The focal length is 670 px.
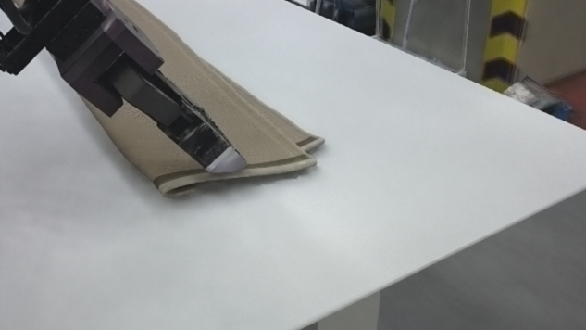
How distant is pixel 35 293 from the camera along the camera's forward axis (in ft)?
1.50

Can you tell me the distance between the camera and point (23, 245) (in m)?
0.50

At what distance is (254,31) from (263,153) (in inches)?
14.57

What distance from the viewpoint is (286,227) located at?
1.732 ft

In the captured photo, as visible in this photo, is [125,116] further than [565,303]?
No

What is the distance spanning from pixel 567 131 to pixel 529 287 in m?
1.12

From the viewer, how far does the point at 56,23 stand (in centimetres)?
43.6

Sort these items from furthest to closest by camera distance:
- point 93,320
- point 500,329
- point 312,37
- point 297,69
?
point 500,329 > point 312,37 > point 297,69 > point 93,320

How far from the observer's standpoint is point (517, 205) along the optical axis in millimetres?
560

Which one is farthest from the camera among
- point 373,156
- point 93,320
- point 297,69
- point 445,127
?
point 297,69

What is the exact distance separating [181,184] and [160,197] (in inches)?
1.05

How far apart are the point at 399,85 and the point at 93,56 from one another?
421mm

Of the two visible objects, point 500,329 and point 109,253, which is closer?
point 109,253

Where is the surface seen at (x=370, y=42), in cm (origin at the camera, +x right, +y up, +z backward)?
(10.5, 16.5, -90.2)

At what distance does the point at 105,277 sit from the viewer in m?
0.47

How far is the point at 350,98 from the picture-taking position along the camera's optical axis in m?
0.74

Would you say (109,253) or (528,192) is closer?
(109,253)

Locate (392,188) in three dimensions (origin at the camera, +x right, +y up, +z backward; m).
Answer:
(0.087, -0.020, -0.580)

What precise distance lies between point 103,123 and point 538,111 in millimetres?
453

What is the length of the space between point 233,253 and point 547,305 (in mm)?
1347

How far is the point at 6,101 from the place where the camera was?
0.72 metres

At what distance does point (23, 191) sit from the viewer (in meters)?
0.57

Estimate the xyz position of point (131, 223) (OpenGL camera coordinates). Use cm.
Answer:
(-12.7, -4.6, -52.9)
